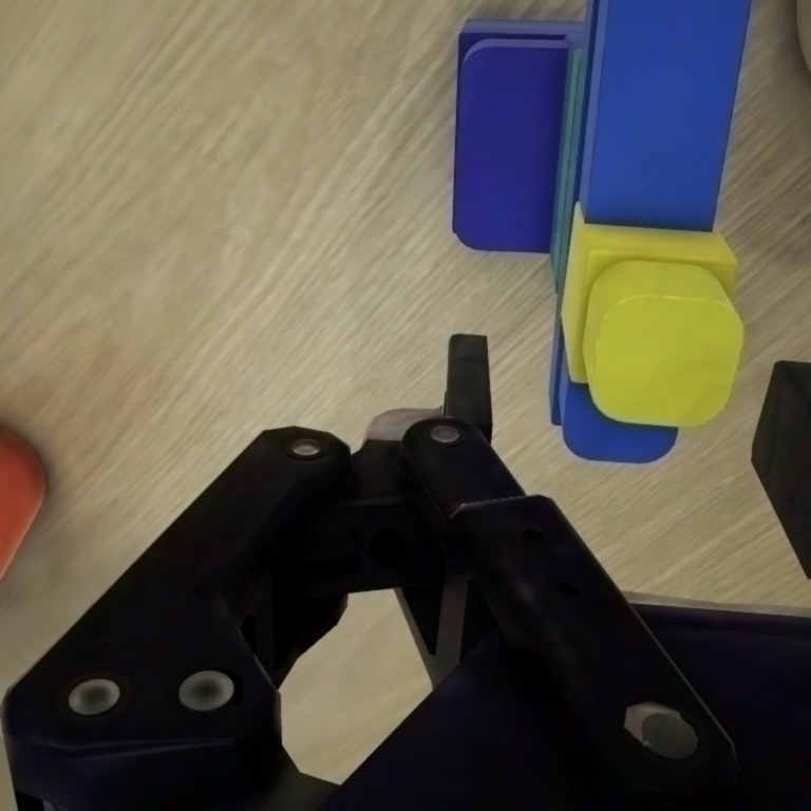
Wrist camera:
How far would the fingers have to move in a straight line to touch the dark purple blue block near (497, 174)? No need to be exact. ~13 centimetres
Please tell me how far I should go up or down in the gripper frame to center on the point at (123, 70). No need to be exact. Up by 3 centimetres
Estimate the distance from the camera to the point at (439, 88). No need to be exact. ~34 centimetres
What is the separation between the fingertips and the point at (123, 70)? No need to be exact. ~26 centimetres
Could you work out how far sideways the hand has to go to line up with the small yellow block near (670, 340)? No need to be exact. Right by 1 centimetre
